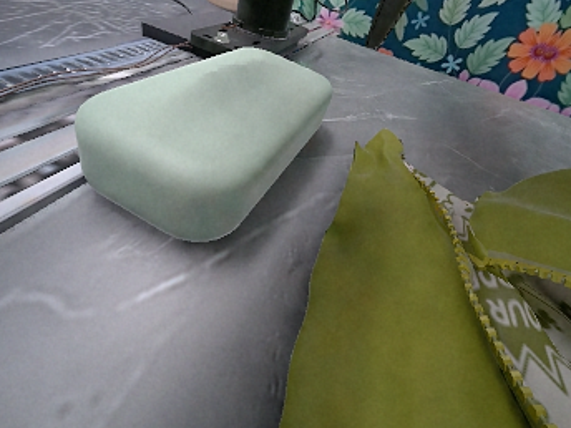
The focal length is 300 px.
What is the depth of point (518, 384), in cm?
9.0
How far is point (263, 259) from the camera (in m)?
0.136
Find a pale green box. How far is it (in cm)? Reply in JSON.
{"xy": [249, 107], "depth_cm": 15.9}
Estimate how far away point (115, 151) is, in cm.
11.4
